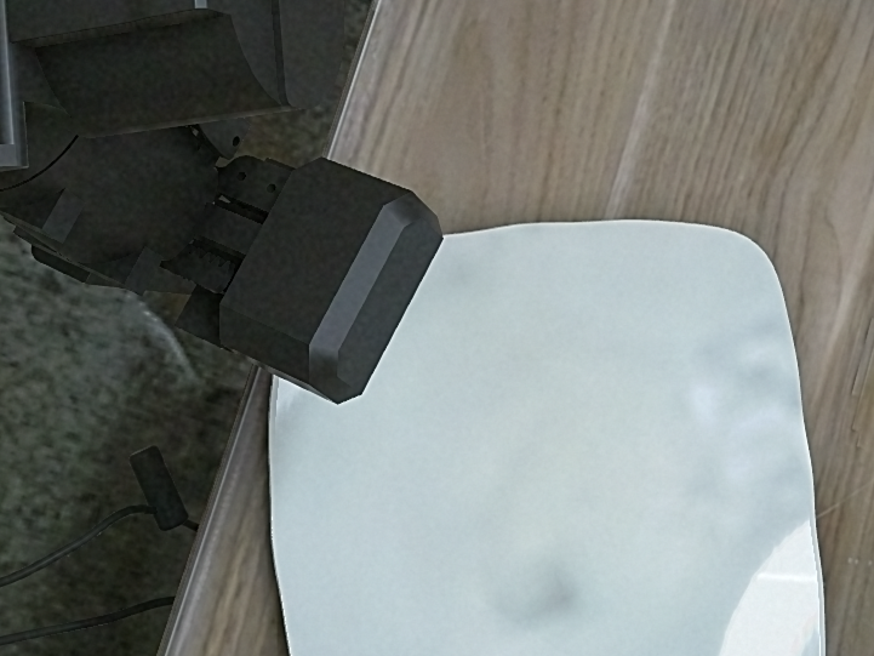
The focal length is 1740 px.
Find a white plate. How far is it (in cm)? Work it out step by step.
Position in the image: (464, 583)
Endpoints: (271, 548), (812, 475)
Size in pixels = √((812 - 271)² + (548 - 475)²) = 546 px
True size ≈ 21.2 cm
Distance from the camera = focal length · true size / size in pixels = 1740 · 21.2 / 546 = 67.6 cm
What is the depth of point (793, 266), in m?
0.695
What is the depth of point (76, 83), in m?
0.410
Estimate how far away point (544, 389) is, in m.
0.661
